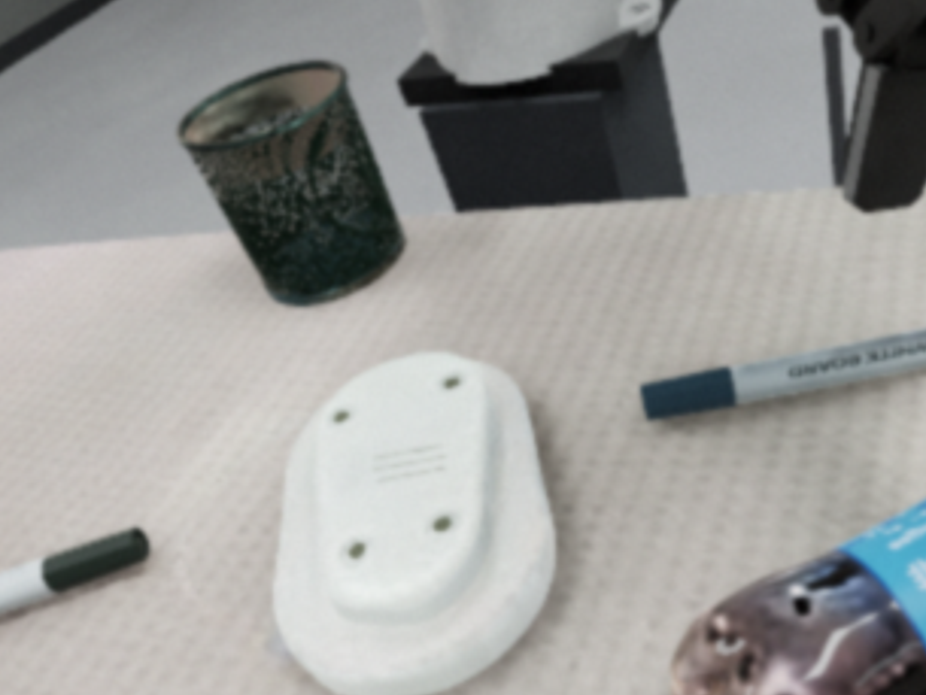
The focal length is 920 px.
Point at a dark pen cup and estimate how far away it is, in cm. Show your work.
Location: (356, 256)
Opposite edges: (246, 76), (355, 292)
Size in the image = sqrt((355 - 246)^2 + (292 - 76)^2) = 242 px
Physical size: about 13.0 cm
Distance from the camera = focal length * physical size / size in the image = 920 * 13.0 / 242 = 49.4 cm
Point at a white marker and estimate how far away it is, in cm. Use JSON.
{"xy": [760, 380], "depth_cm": 34.9}
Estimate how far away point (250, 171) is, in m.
0.440
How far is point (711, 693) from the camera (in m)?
0.225
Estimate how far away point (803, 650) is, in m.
0.215
